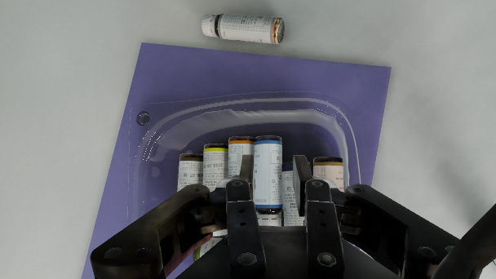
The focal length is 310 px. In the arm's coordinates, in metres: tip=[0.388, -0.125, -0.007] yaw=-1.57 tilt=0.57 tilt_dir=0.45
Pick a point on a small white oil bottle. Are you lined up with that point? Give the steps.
Small white oil bottle: at (230, 30)
Where the gripper would land: (289, 172)
Offset right in the image: about -0.055 m
Offset up in the image: about 0.134 m
Image right, in the arm's axes = (cos(yaw), sin(yaw)) = (cos(-1.57), sin(-1.57)) = (0.001, -1.000)
Image up, in the arm's axes = (-sin(yaw), cos(yaw)) = (1.000, 0.001)
Move = offset right * image right + offset up * image up = -0.055 * (0.001, -1.000) + 0.134 * (1.000, 0.001) = (0.134, 0.055) m
New position = tip + move = (0.388, -0.125) + (0.134, 0.055) = (0.522, -0.070) m
Length of the move = sqrt(0.134^2 + 0.055^2) = 0.145 m
Lined up (within 0.02 m)? 0.145 >= 0.02, so no
